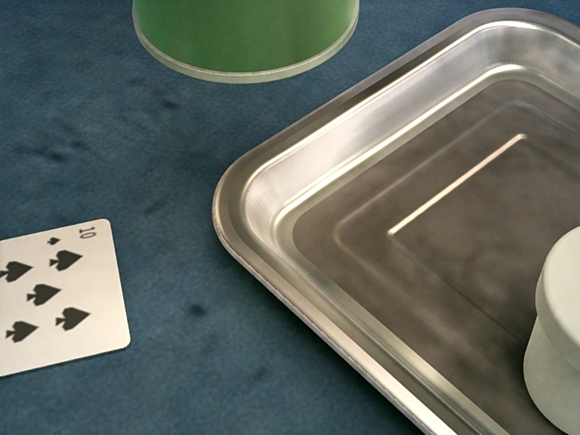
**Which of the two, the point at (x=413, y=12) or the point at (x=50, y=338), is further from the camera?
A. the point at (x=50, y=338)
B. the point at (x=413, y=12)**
B

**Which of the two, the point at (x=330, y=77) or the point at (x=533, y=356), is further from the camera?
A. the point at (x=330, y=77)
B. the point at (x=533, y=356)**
A

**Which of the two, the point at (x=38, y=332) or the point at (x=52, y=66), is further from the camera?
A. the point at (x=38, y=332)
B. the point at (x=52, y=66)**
B

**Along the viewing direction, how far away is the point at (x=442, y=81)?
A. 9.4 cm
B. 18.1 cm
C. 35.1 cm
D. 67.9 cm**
C

